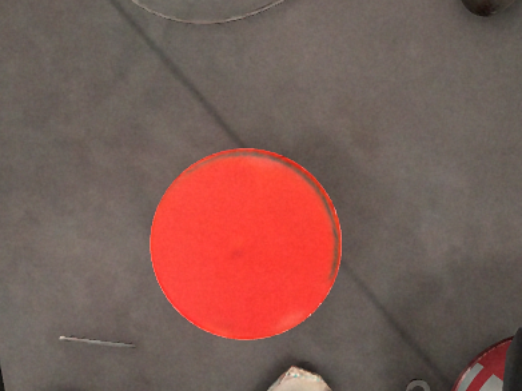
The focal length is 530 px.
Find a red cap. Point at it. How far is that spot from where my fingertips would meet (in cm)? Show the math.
Where the fingertips would meet: at (253, 389), depth: about 8.5 cm
Red cap: at (232, 214), depth: about 14.9 cm
Ahead = object depth - fingertip depth = 14.9 - 8.5 = 6.4 cm
Right of the fingertips: about -0.6 cm
Down from the fingertips: about -3.0 cm
Total distance = sqrt(ahead^2 + right^2 + down^2) = sqrt(6.4^2 + (-0.6)^2 + (-3.0)^2) = 7.1 cm
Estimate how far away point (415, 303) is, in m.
0.200
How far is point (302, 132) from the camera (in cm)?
19.9
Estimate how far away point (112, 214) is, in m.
0.202
